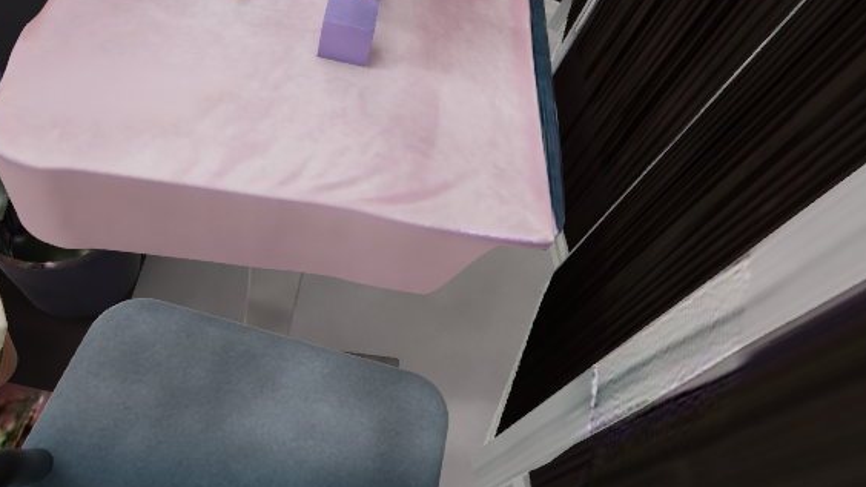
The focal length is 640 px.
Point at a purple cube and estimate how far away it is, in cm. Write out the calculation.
Pixel: (352, 42)
Edge pixels: (322, 20), (374, 32)
Size in the image = √((374 − 322)² + (32 − 20)²) = 53 px
Real size ≈ 7.0 cm
Depth = focal length × real size / size in the image = 640 × 7.0 / 53 = 84.5 cm
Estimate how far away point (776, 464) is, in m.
0.60
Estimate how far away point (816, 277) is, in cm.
58.2
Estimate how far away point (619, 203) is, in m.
1.29
